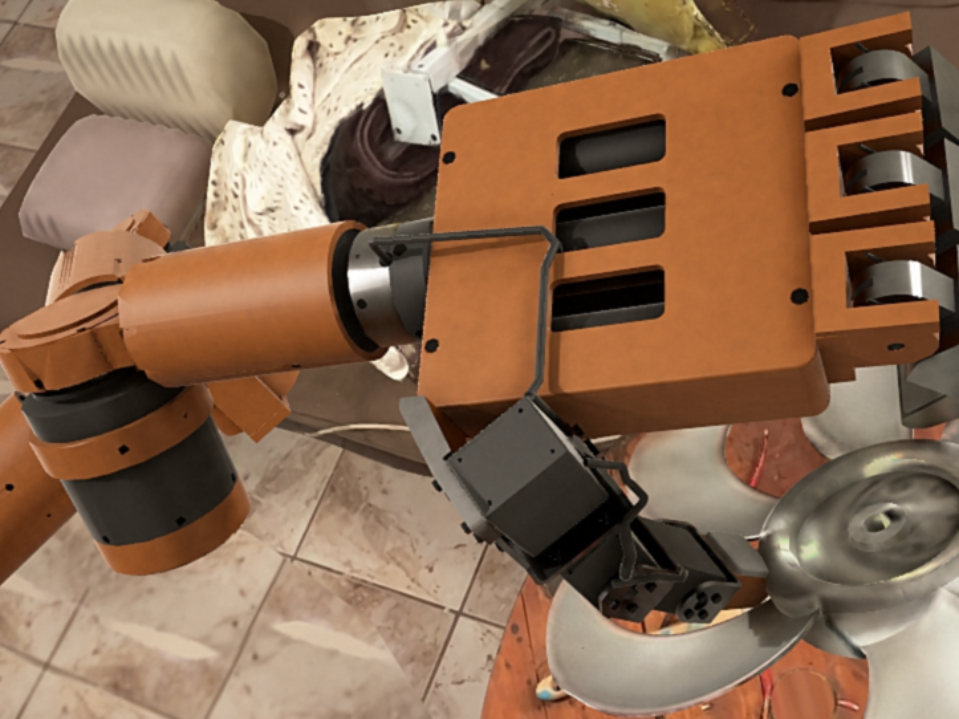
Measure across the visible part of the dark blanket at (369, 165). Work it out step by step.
Actual size ≈ 14.5 cm
Endpoints: (339, 124), (402, 210)
Apparent size = √((402 - 339)² + (210 - 124)²) = 107 px
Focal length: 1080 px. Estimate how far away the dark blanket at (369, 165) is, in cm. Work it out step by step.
Depth = focal length · actual size / apparent size = 1080 · 14.5 / 107 = 146.4 cm
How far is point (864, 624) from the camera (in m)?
0.391
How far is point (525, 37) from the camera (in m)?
1.387
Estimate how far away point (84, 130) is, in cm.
181.5
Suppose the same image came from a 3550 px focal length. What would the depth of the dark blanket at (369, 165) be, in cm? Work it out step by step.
Depth = focal length · actual size / apparent size = 3550 · 14.5 / 107 = 481.1 cm
